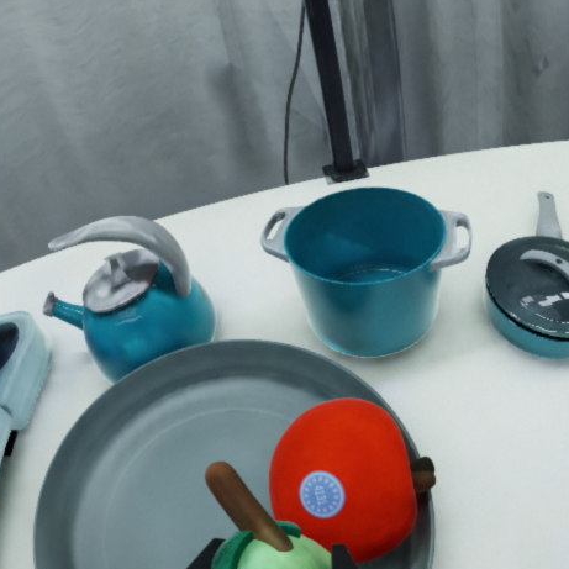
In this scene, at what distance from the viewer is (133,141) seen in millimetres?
875

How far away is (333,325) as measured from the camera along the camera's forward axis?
26.7 cm

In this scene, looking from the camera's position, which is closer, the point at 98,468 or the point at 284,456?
the point at 284,456

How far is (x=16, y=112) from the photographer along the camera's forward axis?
0.764 m

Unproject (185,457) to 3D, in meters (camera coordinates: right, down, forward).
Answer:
(-0.070, 0.118, 0.253)

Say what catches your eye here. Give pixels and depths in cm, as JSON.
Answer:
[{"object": "red fruit plushie", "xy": [344, 494], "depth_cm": 14.5}, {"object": "teal pot", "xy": [349, 295], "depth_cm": 23.7}, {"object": "cookware", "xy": [567, 295], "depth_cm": 23.4}, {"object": "teal kettle", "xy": [143, 330], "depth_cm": 28.2}]

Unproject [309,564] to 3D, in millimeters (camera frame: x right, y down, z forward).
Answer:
(5, 74, 87)

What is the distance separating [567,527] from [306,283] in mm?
225

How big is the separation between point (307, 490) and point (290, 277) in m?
0.240

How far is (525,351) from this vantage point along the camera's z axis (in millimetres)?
248

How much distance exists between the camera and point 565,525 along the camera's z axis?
0.160m

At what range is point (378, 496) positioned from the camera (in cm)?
14.4

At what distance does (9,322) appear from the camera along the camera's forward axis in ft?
1.177

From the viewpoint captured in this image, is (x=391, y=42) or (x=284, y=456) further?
(x=391, y=42)

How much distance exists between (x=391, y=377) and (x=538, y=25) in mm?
1070

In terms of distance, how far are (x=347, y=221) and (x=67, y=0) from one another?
0.829 m

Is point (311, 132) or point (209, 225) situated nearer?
point (209, 225)

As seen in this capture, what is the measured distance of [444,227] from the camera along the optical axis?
24.9 cm
